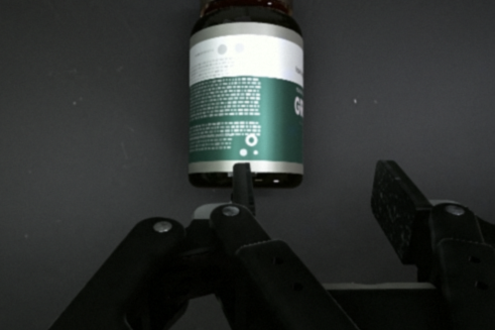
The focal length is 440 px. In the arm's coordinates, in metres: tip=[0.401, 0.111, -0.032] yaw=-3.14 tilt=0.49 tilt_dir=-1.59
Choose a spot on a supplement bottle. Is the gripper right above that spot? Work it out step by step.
Supplement bottle: at (259, 113)
Spot straight below the gripper: (289, 184)
Error right in the image ≈ -0.016 m
Error up in the image ≈ 0.034 m
Image right, in the arm's axes = (cos(yaw), sin(yaw)) = (cos(-3.14), sin(-3.14)) = (-1.000, -0.002)
Image up, in the arm's axes = (-sin(yaw), cos(yaw)) = (0.002, -1.000)
Move = error right × image right + error up × image up = -0.016 × (-1.000, -0.002) + 0.034 × (0.002, -1.000) = (0.016, -0.034) m
New position = tip + move = (0.401, 0.111) + (0.016, -0.034) = (0.417, 0.077) m
Distance to move = √(0.016² + (-0.034)²) = 0.038 m
Lined up (within 0.02 m)? 0.038 ≥ 0.02, so no
